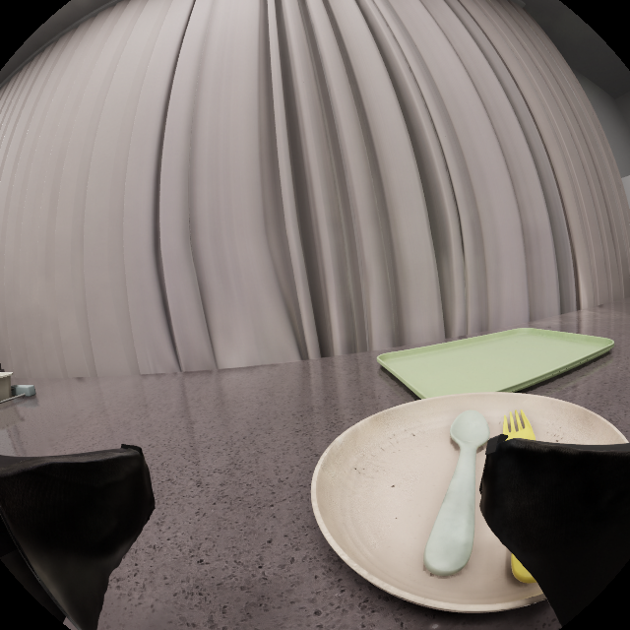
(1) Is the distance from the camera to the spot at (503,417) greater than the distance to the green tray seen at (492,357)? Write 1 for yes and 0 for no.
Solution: 0
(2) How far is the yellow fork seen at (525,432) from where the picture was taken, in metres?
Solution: 0.149 metres
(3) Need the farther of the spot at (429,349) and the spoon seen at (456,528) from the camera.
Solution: The spot at (429,349)
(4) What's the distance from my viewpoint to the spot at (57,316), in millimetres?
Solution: 588 millimetres
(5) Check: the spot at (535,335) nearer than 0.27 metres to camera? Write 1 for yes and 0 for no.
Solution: 0
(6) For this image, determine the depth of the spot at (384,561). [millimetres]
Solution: 85 millimetres
